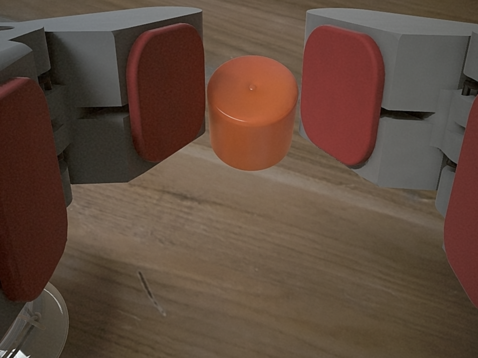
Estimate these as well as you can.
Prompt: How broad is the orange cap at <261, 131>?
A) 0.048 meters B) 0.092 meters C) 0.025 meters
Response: C)

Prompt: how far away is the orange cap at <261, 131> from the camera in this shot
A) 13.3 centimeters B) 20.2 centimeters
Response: A)

